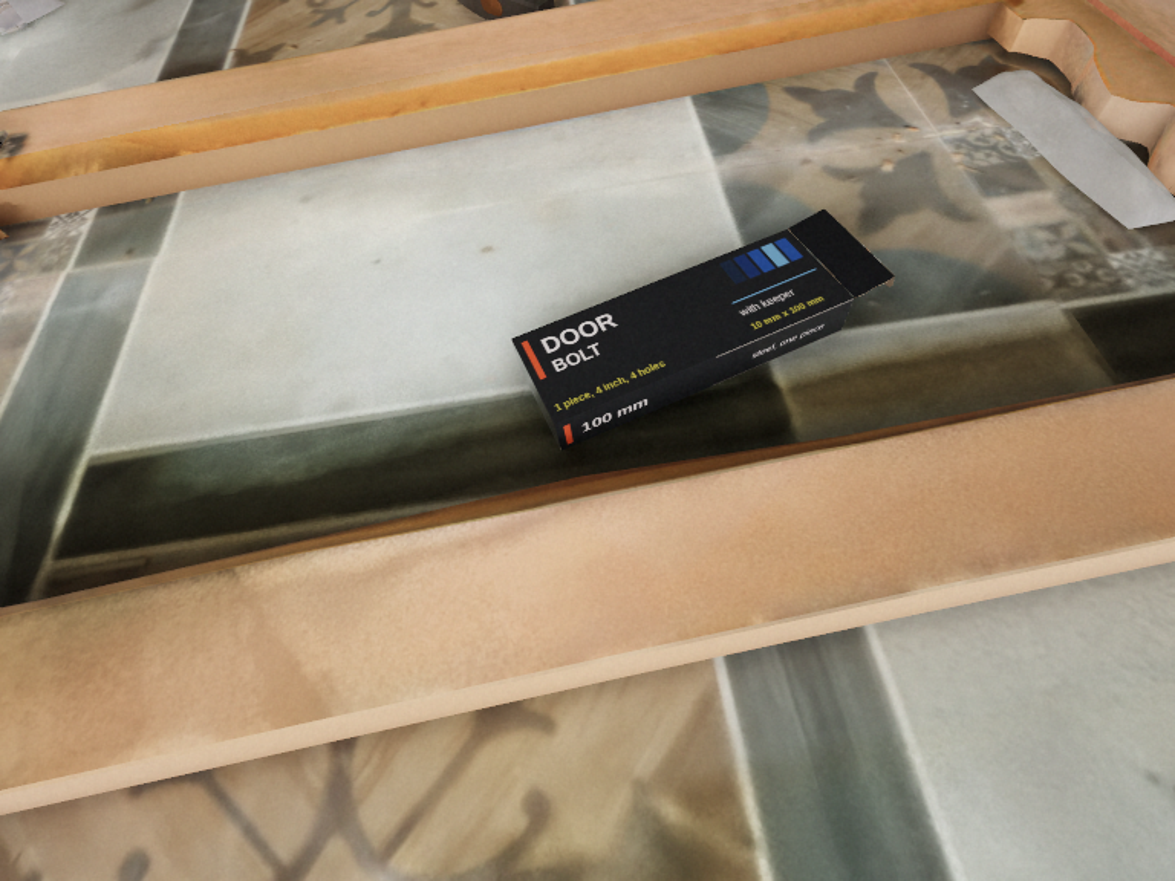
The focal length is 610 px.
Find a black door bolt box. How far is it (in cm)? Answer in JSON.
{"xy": [781, 276], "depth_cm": 25.8}
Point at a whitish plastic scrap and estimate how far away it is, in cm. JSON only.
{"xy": [1062, 117], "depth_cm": 30.6}
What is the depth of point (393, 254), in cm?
31.6
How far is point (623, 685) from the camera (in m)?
0.20
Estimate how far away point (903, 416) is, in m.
0.24
